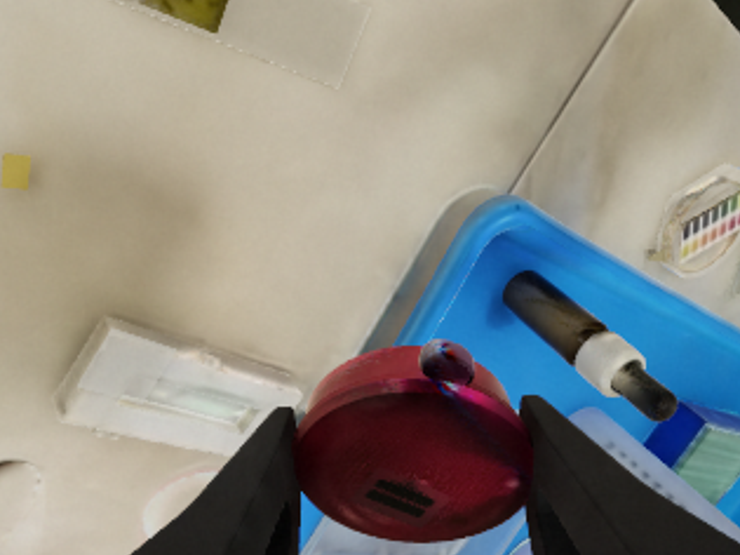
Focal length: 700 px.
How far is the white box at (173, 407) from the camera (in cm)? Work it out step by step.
Actual size: about 3.5 cm
Opposite edges: (162, 444), (194, 345)
Size in the image = sqrt((194 - 162)^2 + (444 - 345)^2) = 104 px
Depth = focal length * actual size / size in the image = 700 * 3.5 / 104 = 23.6 cm
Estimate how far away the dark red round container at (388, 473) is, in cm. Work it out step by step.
Actual size: about 3.5 cm
Opposite edges: (293, 466), (524, 425)
Size in the image = sqrt((524 - 293)^2 + (466 - 425)^2) = 235 px
Depth = focal length * actual size / size in the image = 700 * 3.5 / 235 = 10.4 cm
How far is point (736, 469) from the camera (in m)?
0.444
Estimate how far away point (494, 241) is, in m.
0.281
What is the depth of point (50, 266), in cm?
20.7
